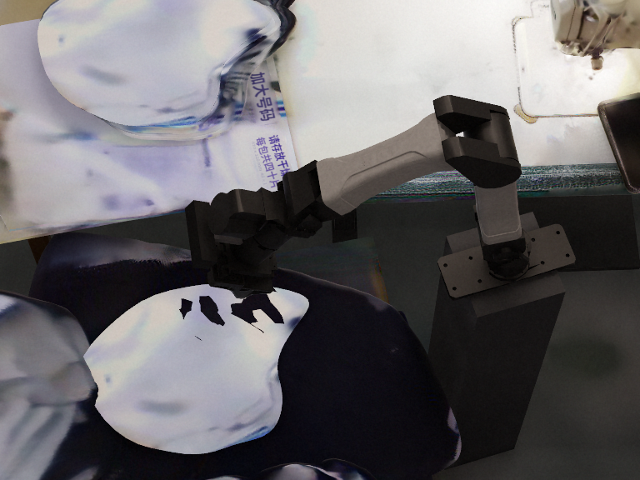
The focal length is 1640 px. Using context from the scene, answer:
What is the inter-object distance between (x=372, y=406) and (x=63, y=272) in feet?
1.765

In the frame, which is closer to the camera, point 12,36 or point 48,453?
point 48,453

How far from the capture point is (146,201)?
8.174 feet

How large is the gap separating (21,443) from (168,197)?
1.405 ft

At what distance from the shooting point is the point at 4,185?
8.217 ft

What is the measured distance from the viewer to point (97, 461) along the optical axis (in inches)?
95.81

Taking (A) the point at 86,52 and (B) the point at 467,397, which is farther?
(B) the point at 467,397

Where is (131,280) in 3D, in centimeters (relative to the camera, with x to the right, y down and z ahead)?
(-29.7, 6.4, 257.8)

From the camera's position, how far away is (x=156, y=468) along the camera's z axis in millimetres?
2451

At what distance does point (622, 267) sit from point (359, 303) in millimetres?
810

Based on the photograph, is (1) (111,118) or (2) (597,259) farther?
(2) (597,259)

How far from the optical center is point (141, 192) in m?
2.498

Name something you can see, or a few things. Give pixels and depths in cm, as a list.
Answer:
- sewing machine tension knob [598, 63]: 245.9 cm

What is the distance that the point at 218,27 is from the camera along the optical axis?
2570 mm

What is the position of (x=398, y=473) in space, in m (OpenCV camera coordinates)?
(0.119, 0.354, 2.479)

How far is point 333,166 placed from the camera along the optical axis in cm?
213.0

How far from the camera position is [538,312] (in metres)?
2.485

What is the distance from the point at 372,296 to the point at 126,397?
1.371 feet
